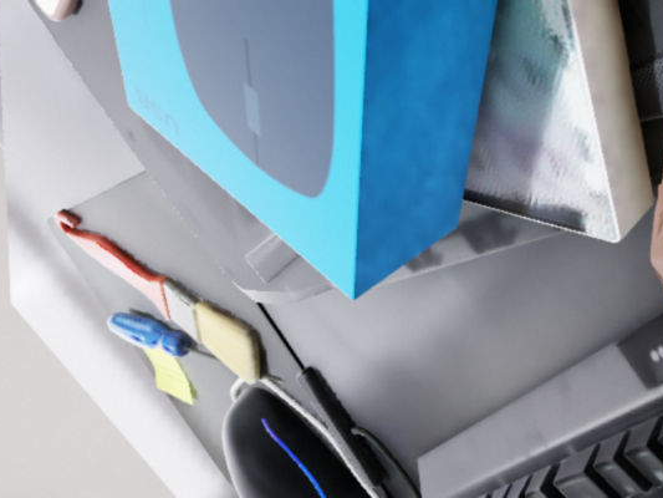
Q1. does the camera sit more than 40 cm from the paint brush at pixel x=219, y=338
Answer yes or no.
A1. yes

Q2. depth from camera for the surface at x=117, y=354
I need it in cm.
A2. 77.7 cm

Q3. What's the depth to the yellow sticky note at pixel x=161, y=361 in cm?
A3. 68.1 cm

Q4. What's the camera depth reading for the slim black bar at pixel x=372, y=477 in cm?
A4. 51.1 cm

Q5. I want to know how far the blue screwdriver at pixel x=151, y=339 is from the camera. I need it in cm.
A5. 62.0 cm

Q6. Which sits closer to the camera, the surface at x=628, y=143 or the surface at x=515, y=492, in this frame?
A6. the surface at x=628, y=143

